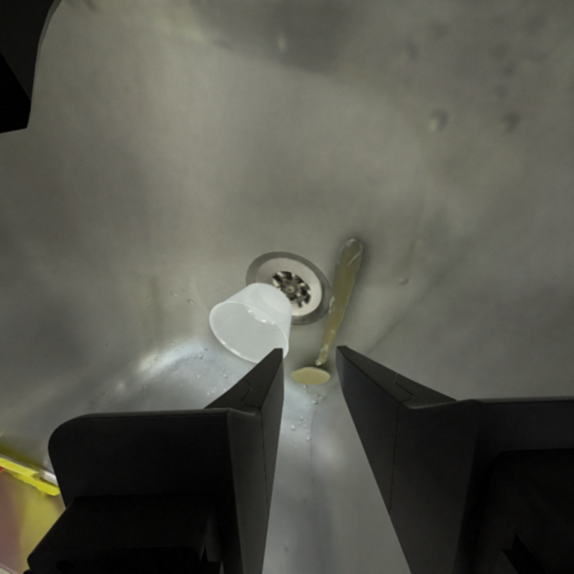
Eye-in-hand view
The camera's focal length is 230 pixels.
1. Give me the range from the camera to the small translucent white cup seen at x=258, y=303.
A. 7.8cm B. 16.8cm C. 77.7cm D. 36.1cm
B
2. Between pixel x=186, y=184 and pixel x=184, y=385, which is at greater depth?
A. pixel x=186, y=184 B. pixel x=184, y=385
B
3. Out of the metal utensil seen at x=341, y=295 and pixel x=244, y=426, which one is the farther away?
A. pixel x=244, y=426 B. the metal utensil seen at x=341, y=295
B
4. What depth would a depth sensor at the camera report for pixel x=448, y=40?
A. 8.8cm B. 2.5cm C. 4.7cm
A
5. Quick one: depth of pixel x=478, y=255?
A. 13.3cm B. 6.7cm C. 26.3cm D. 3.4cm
A
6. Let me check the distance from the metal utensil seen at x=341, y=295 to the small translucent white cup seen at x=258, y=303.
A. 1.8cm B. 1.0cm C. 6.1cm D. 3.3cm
C
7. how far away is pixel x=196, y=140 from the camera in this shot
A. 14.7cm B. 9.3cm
A
